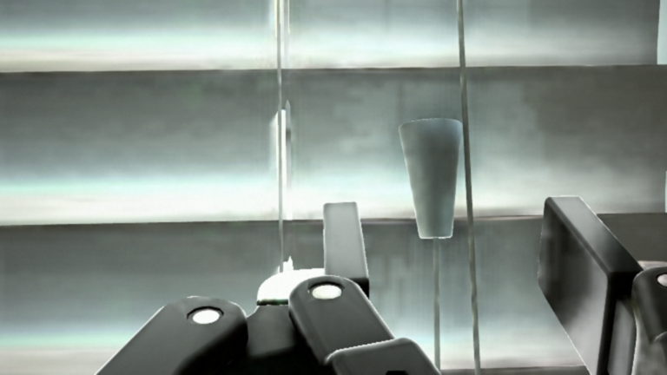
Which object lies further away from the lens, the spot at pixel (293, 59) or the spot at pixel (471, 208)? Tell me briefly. That's the spot at pixel (293, 59).
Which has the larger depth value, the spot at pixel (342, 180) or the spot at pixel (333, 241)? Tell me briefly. I'd go with the spot at pixel (342, 180).
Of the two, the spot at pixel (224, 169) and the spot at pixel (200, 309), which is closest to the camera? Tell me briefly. The spot at pixel (200, 309), it seems.
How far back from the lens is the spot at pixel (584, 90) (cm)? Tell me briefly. Depth: 22.7 cm.
